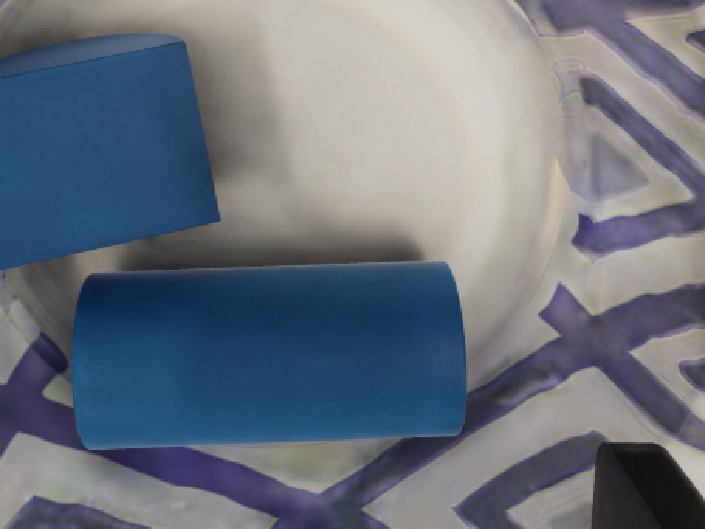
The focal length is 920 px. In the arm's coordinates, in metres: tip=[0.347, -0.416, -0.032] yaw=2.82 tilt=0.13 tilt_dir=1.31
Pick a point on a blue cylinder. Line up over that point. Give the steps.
Blue cylinder: at (196, 326)
Where the gripper would land: (270, 344)
Gap right in the image ≈ -0.011 m
Gap up in the image ≈ 0.003 m
Image right, in the arm's axes = (cos(yaw), sin(yaw)) = (cos(2.82), sin(2.82)) = (-0.949, 0.316)
Image up, in the arm's axes = (-sin(yaw), cos(yaw)) = (-0.316, -0.949)
Move = gap right · image right + gap up · image up = -0.011 · (-0.949, 0.316) + 0.003 · (-0.316, -0.949) = (0.009, -0.006) m
Target = tip + move = (0.347, -0.416) + (0.009, -0.006) = (0.356, -0.422) m
Length of the move = √(0.009² + (-0.006)²) = 0.011 m
Lined up already (within 0.02 m)? 0.011 < 0.02, so yes
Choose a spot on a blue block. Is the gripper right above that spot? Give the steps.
Blue block: at (137, 174)
Where the gripper would land: (270, 344)
Gap right in the image ≈ -0.020 m
Gap up in the image ≈ 0.025 m
Image right, in the arm's axes = (cos(yaw), sin(yaw)) = (cos(2.82), sin(2.82)) = (-0.949, 0.316)
Image up, in the arm's axes = (-sin(yaw), cos(yaw)) = (-0.316, -0.949)
Move = gap right · image right + gap up · image up = -0.020 · (-0.949, 0.316) + 0.025 · (-0.316, -0.949) = (0.011, -0.030) m
Target = tip + move = (0.347, -0.416) + (0.011, -0.030) = (0.358, -0.446) m
Length of the move = √(0.011² + (-0.030)²) = 0.032 m
Lined up (within 0.02 m)? 0.032 ≥ 0.02, so no
